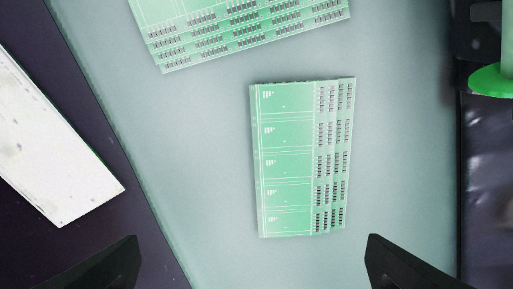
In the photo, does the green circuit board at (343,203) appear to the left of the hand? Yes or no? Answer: No.
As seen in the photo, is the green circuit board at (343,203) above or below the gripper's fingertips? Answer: Above.
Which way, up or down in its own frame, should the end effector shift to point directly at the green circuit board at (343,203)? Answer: Down.
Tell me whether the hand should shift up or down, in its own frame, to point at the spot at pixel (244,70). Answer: Up.
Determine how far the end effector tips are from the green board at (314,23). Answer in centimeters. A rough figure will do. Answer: About 23 centimeters.
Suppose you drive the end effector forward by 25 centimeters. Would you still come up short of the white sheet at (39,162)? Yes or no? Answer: No.
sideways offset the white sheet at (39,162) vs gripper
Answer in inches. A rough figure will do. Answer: Left 9 inches.
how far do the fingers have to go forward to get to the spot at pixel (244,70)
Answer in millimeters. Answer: About 211 millimeters.
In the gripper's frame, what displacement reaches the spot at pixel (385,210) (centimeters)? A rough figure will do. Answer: Right 17 centimeters, down 14 centimeters, forward 21 centimeters.
